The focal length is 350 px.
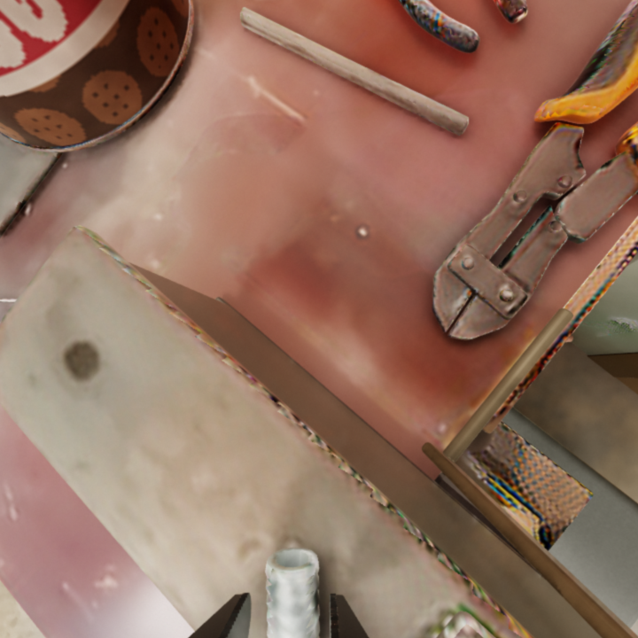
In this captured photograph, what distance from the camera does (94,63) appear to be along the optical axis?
16.8 centimetres

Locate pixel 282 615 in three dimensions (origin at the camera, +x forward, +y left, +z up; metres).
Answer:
(0.060, 0.006, -0.051)

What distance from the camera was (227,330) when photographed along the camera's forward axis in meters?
0.12

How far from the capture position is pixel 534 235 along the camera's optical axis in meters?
0.16

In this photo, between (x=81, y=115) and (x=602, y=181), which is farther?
(x=81, y=115)

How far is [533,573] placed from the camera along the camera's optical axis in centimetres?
13.2

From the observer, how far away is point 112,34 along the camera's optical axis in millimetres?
165

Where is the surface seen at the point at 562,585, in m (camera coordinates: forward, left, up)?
(0.069, -0.049, -0.053)

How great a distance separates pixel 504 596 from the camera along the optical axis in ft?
0.27

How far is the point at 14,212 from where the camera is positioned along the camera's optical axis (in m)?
0.21

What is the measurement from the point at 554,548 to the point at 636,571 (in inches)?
5.52

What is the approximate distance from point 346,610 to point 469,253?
142 millimetres

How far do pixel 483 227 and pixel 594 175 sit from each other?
5.0 centimetres

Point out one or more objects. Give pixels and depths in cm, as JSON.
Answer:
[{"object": "short white cylinder", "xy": [286, 579], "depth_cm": 6.1}, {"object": "flat bar", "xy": [411, 99], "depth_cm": 17.6}, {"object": "thin brown rod", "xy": [575, 591], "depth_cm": 6.7}]

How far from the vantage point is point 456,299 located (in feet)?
0.52

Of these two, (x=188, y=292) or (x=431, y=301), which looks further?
(x=431, y=301)

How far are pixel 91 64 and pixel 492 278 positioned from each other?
0.682 ft

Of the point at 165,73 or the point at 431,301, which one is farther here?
the point at 165,73
